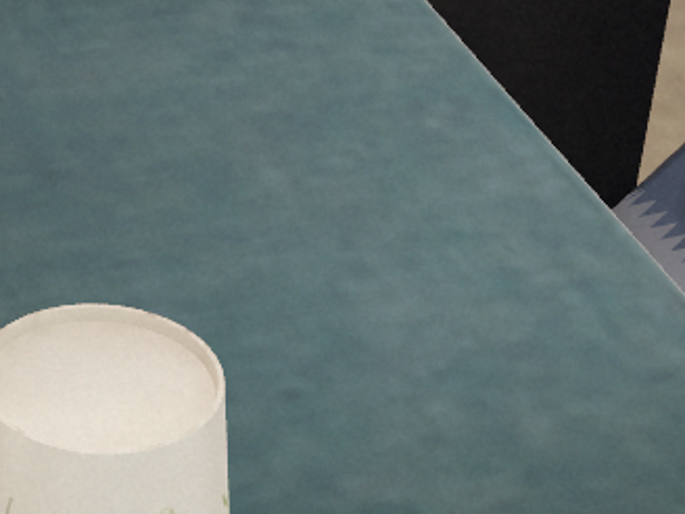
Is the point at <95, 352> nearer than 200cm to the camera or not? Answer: Yes.
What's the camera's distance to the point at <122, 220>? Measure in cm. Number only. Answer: 89.7
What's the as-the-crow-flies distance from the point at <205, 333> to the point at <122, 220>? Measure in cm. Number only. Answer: 5.7
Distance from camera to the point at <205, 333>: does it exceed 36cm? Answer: Yes.
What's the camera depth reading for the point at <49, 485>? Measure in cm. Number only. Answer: 65.0
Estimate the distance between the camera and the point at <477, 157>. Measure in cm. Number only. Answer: 94.2
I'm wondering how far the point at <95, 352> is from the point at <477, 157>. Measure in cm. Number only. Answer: 28.4
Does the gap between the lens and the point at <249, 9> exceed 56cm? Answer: Yes.
